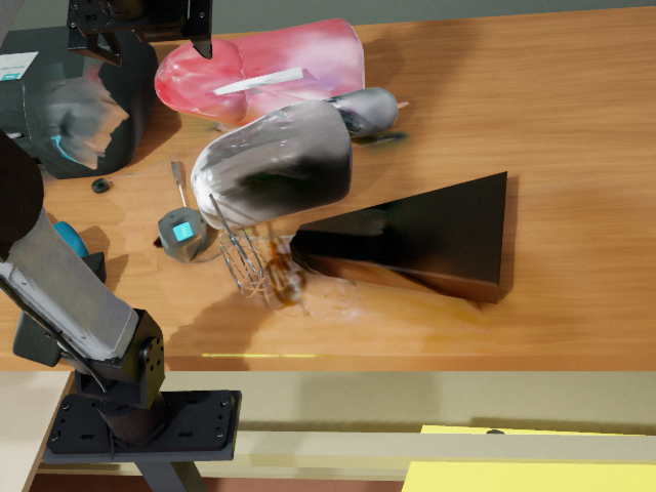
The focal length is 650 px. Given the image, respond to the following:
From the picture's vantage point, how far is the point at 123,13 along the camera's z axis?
23.84 inches

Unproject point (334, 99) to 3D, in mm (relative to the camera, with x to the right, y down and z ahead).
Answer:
(10, -230, 1027)

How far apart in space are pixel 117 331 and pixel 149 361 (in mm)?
54

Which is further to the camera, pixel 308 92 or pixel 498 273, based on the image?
pixel 308 92

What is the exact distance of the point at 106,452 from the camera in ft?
2.309

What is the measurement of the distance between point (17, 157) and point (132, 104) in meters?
0.642

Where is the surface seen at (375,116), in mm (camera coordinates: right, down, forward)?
(75, -204, 1027)

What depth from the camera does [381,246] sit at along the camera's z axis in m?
0.834

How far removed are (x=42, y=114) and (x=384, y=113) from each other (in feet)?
1.716

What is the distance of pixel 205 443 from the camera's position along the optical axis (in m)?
0.691

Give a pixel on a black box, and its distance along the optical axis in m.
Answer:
(444, 254), 0.813 m

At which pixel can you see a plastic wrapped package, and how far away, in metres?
(288, 157), 0.880 metres

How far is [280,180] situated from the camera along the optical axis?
880 millimetres

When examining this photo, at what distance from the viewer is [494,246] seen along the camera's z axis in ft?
2.672

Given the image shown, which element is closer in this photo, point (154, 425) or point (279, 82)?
point (154, 425)

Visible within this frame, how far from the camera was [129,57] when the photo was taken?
3.631ft

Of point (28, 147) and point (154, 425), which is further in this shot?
point (28, 147)

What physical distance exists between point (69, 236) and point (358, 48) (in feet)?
1.722

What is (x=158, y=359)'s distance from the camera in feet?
2.160
